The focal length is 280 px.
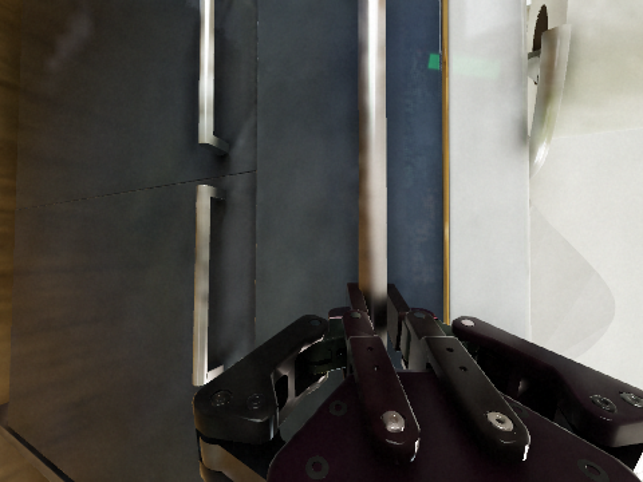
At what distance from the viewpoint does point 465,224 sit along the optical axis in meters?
0.153

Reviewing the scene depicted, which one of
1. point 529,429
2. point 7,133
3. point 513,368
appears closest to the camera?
point 529,429

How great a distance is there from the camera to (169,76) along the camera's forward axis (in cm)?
31.1

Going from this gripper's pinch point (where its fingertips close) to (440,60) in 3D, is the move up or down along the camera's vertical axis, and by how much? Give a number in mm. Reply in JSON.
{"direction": "up", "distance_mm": 145}

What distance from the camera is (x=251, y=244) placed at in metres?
0.249

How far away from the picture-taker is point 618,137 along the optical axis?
23.79 inches

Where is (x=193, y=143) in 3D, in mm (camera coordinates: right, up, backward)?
(-134, 102, -289)

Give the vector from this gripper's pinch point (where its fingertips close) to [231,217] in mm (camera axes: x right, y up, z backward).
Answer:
(-115, 57, -94)

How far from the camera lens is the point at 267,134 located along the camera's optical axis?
9.03 inches

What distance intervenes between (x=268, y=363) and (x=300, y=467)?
0.110ft

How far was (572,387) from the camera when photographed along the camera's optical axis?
8.1 cm

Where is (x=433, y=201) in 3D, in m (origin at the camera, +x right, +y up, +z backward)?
(0.068, 0.024, -0.168)

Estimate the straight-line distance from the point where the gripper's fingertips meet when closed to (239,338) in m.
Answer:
0.145

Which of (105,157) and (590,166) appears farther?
(590,166)

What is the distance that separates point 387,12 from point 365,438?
234 millimetres

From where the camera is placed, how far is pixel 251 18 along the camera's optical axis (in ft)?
0.840

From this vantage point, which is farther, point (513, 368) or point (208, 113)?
point (208, 113)

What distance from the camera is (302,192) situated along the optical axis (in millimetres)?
212

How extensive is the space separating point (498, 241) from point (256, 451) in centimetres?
14.3

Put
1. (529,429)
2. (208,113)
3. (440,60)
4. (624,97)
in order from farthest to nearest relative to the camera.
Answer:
(208,113) → (440,60) → (624,97) → (529,429)

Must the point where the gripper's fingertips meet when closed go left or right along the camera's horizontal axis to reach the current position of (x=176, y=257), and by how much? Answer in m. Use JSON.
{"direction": "left", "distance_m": 0.185}

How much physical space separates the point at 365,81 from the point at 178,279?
0.260 m

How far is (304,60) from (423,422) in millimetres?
238

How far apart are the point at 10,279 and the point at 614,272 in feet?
4.325

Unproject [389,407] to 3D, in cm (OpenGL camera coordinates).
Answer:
(1.7, -4.1, -6.9)

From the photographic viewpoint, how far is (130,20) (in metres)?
0.351
